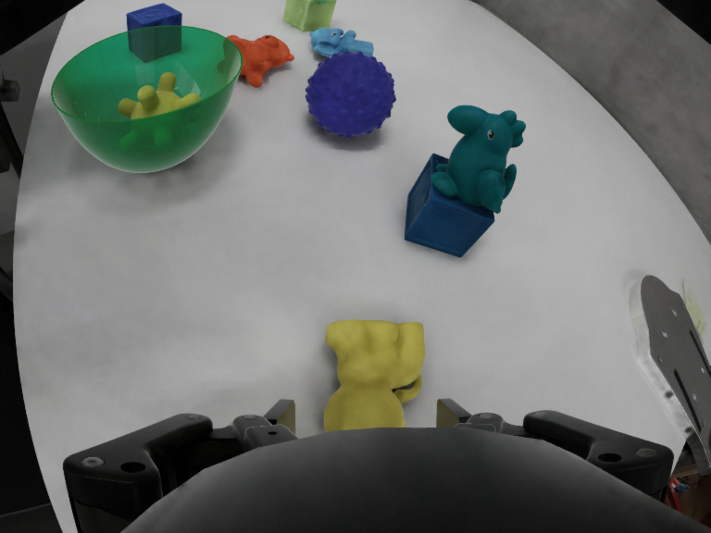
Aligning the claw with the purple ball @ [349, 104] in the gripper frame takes 0.4 inches left and 8.8 inches up.
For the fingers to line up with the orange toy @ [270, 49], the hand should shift 4.0 inches left.
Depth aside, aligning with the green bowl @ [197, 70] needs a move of 5.9 inches left and 10.3 inches up.
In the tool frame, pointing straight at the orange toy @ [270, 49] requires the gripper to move up.
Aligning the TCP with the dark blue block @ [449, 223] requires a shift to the right.
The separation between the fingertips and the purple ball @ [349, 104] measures 9.7 inches.
